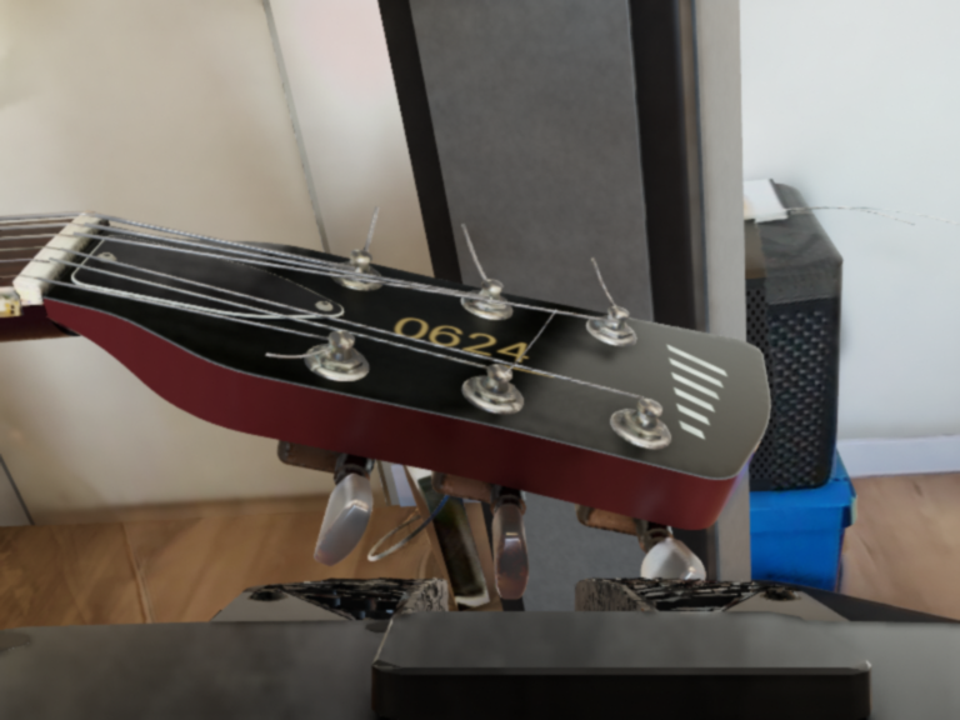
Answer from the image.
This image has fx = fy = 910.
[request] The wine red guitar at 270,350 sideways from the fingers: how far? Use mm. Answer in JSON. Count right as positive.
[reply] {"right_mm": -52}
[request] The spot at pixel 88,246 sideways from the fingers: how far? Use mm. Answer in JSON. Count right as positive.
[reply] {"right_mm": -99}
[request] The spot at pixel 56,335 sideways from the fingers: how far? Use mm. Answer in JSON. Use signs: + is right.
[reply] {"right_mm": -101}
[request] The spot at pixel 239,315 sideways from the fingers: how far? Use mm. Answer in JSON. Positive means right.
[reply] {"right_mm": -61}
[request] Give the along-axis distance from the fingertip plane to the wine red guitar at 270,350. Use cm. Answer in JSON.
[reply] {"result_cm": 1.4}
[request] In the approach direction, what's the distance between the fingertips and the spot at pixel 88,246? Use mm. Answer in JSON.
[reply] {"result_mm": 31}
